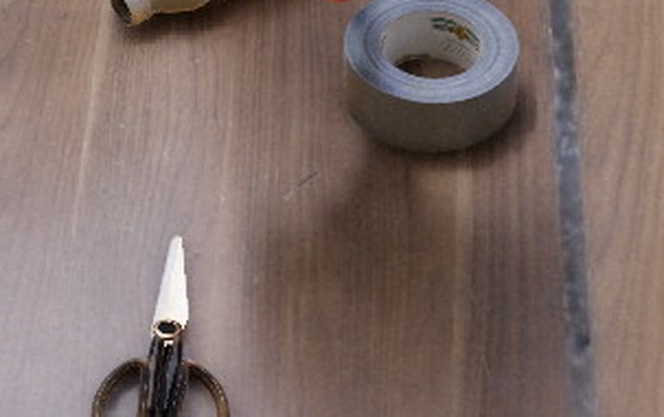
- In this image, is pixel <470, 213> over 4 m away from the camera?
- no
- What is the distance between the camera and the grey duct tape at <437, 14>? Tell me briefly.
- I'd estimate 2.64 m.
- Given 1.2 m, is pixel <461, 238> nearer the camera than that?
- no
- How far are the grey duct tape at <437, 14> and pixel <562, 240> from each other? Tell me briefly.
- 0.22 m
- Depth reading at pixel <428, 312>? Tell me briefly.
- Roughly 2.47 m.
